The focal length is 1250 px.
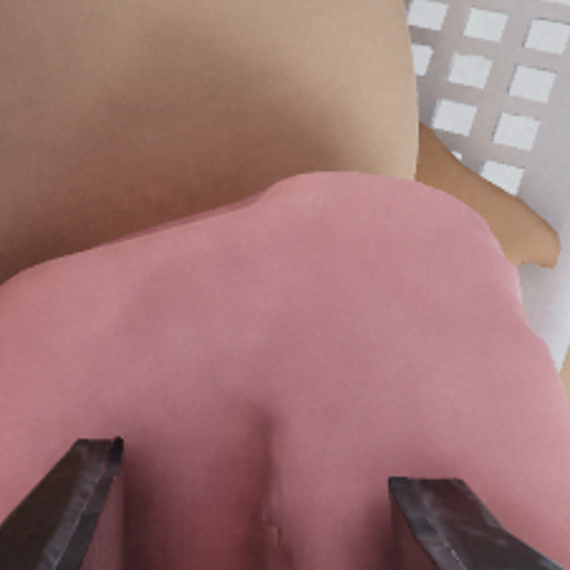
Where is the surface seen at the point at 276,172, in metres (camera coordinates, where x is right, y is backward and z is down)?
(-0.001, -0.202, -0.018)

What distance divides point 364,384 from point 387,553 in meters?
0.016

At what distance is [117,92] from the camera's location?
17.2cm

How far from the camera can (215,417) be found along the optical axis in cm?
12.8

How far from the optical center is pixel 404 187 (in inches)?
6.48

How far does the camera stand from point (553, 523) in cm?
11.9

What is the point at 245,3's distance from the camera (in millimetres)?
190

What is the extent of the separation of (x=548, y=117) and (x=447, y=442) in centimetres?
15.2

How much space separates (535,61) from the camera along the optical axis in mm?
261

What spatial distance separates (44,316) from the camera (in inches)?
5.70

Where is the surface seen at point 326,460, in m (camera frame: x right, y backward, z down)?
(0.004, -0.120, 0.016)

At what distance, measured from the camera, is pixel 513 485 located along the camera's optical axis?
0.391ft

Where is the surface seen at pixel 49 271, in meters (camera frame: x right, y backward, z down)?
(-0.029, -0.153, -0.002)

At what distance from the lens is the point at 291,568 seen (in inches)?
4.76
